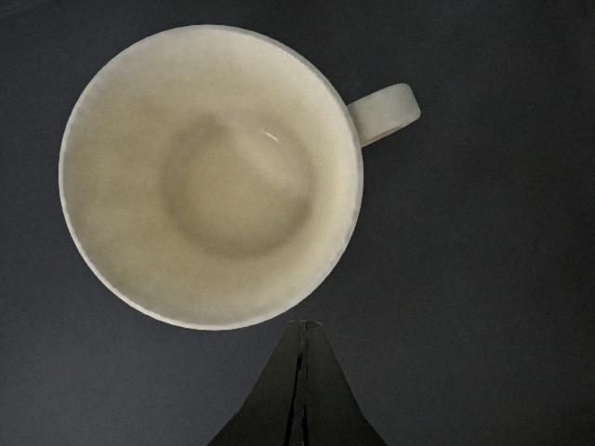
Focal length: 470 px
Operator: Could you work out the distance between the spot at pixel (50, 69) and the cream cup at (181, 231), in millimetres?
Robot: approx 91mm
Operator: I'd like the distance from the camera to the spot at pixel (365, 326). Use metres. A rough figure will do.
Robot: Maybe 0.21m.
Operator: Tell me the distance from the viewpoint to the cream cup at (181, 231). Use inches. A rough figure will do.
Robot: Estimated at 8in.
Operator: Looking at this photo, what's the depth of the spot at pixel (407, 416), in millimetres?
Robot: Close to 208mm.
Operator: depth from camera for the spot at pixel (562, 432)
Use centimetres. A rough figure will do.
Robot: Approximately 20cm.
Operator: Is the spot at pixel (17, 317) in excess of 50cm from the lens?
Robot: no
